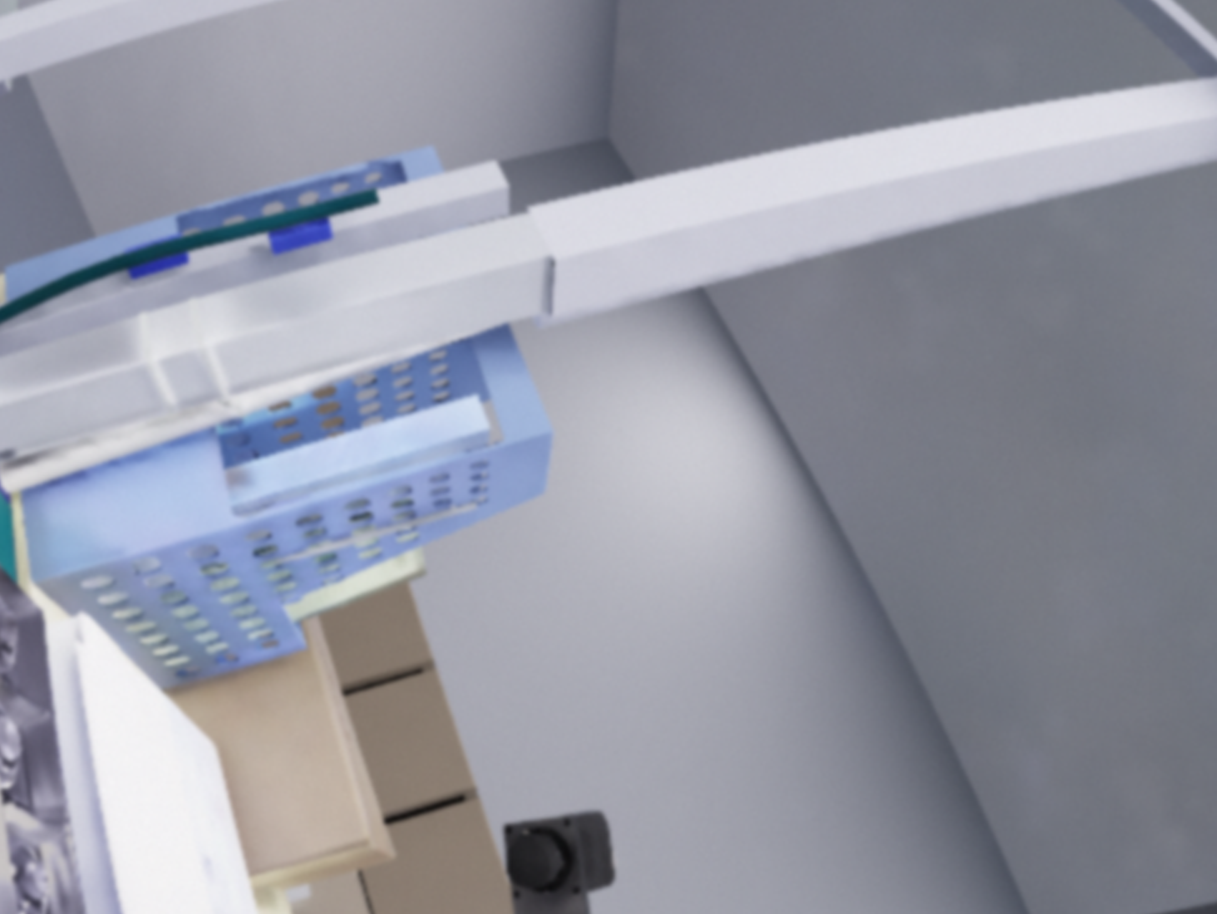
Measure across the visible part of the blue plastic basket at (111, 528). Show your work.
Physical size ≈ 31.6 cm
Opposite edges: (57, 605), (551, 435)
Size in pixels = √((551 - 57)² + (605 - 435)²) = 522 px
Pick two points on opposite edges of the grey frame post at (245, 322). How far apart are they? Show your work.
Physical size ≈ 5.7 cm
Opposite edges: (236, 286), (262, 386)
Size in pixels = √((262 - 236)² + (386 - 286)²) = 103 px
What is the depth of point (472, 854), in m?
1.721
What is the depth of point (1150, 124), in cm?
57.0
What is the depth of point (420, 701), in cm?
189.1
